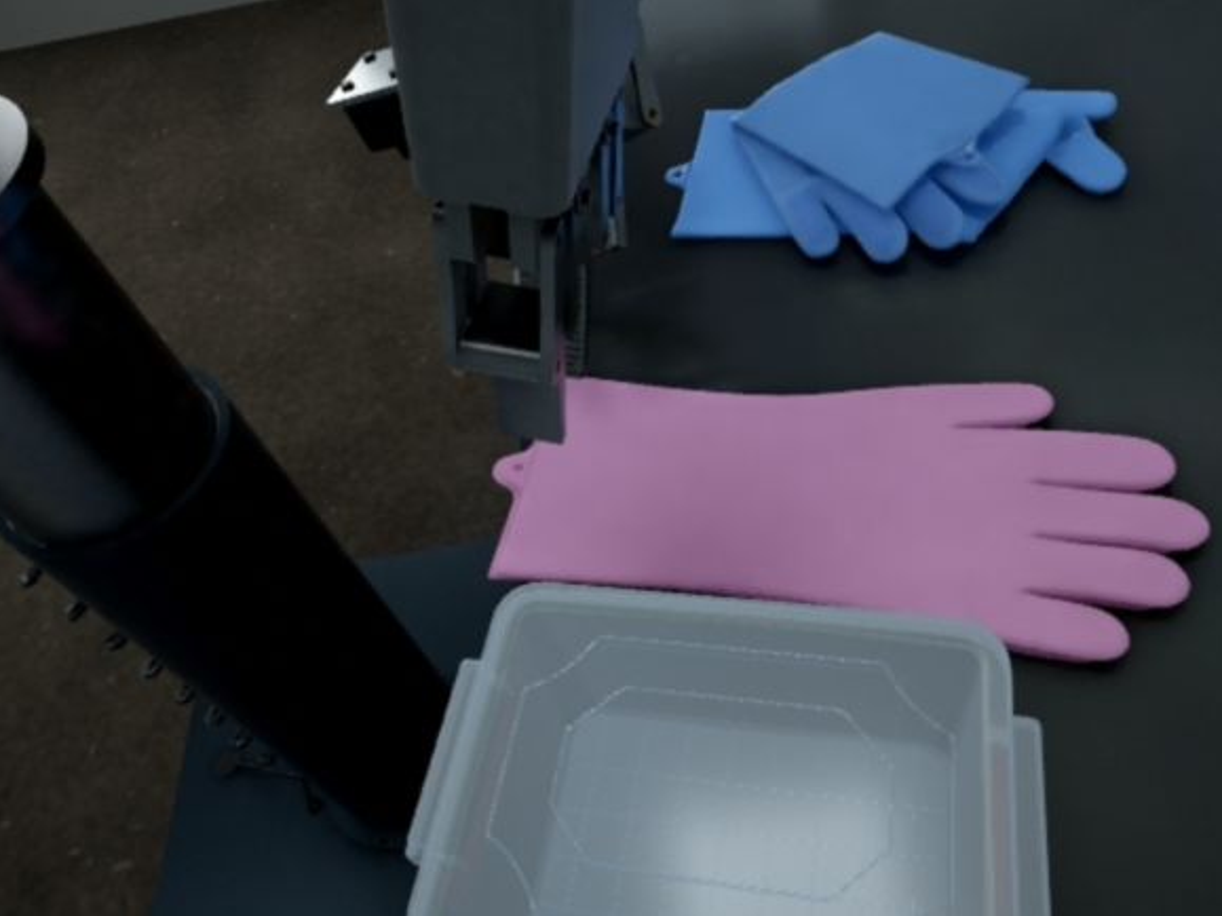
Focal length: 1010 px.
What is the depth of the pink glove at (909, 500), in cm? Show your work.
Real size: about 32.9 cm
Endpoints: (534, 447), (1202, 542)
Size in pixels = sqrt((1202 - 534)^2 + (542 - 447)^2) = 675 px
Depth = focal length * real size / size in pixels = 1010 * 32.9 / 675 = 49.2 cm
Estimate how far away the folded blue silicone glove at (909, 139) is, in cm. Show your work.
Real size: about 16.7 cm
Endpoints: (780, 213), (1021, 76)
Size in pixels = sqrt((1021 - 780)^2 + (213 - 76)^2) = 277 px
Depth = focal length * real size / size in pixels = 1010 * 16.7 / 277 = 60.9 cm
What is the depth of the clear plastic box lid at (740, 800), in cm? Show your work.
Real size: about 20.3 cm
Endpoints: (437, 746), (1042, 854)
Size in pixels = sqrt((1042 - 437)^2 + (854 - 746)^2) = 615 px
Depth = focal length * real size / size in pixels = 1010 * 20.3 / 615 = 33.3 cm
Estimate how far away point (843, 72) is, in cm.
66.8
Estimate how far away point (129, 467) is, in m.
0.580
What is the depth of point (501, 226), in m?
0.278
